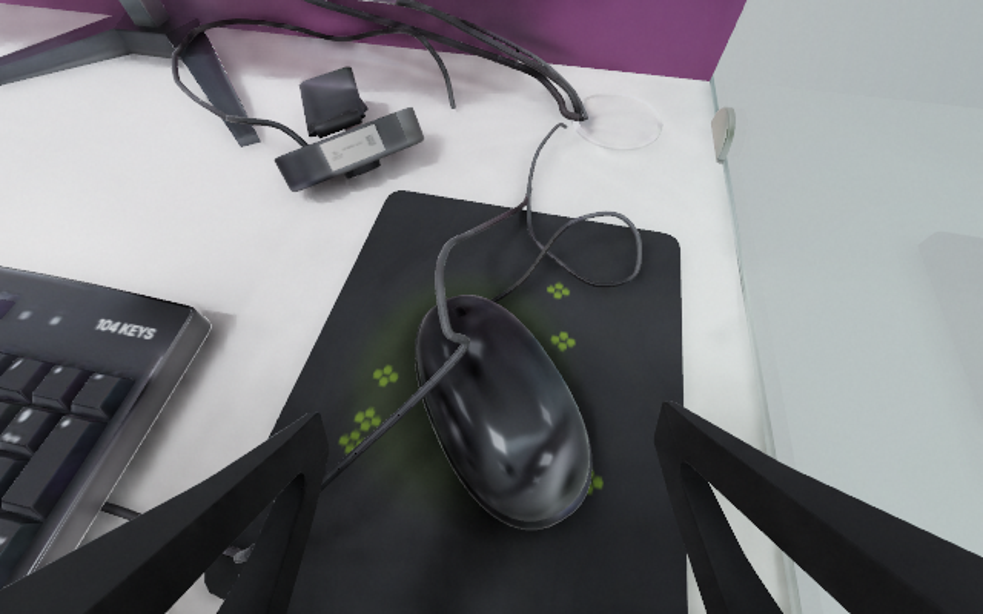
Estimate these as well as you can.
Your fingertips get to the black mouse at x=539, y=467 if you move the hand 2 centimeters to the right, 4 centimeters down and 2 centimeters forward.
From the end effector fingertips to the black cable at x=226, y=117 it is 28 centimeters.
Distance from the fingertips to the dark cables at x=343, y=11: 35 centimeters.
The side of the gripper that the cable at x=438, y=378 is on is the left.
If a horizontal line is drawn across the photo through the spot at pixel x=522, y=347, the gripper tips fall below it.
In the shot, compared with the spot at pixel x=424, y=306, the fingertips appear lower.
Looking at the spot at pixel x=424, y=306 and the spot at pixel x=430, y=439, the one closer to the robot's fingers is the spot at pixel x=430, y=439.
